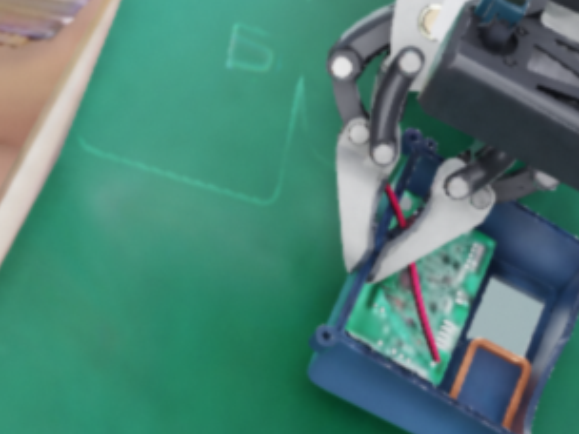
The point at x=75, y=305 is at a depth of 954 millimeters.
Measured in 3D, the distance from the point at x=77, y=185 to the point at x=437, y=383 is 151 millimeters.
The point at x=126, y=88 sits 1005 millimeters from the camera.
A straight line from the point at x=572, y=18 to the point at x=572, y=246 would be 108 millimeters long.
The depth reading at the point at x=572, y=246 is 976 millimeters.
